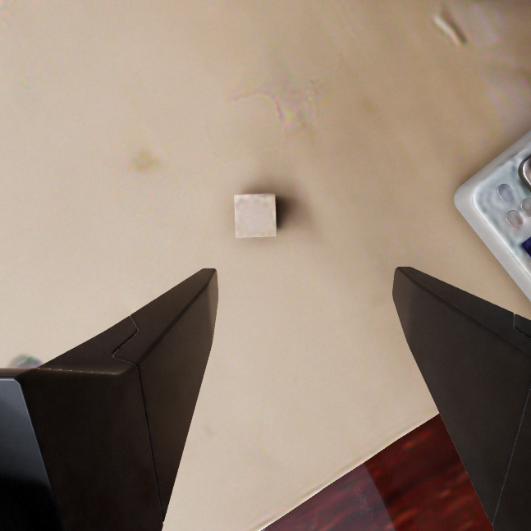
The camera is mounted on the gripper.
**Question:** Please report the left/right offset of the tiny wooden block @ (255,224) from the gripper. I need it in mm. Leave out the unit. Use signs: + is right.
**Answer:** -17

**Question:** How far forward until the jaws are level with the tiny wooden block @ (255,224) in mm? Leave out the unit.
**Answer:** 53

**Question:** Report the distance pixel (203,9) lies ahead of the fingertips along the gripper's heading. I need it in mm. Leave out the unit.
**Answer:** 103

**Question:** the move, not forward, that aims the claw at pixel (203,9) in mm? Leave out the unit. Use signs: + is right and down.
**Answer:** [-44, -90]

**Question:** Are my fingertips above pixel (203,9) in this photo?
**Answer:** no

